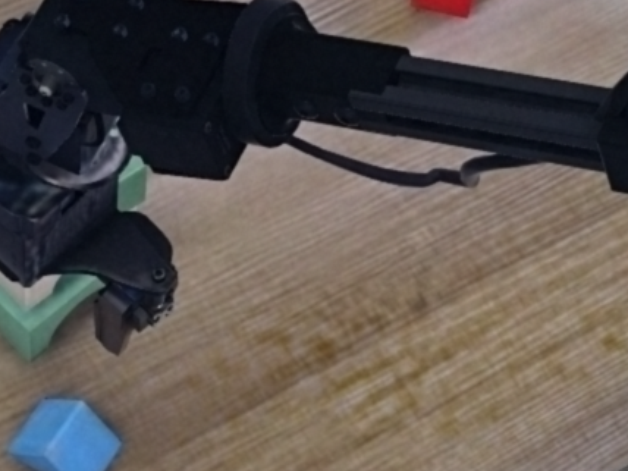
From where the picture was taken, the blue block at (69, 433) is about 1106 mm away.
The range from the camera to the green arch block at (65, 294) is 1125 mm.
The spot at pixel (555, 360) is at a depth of 1163 mm.
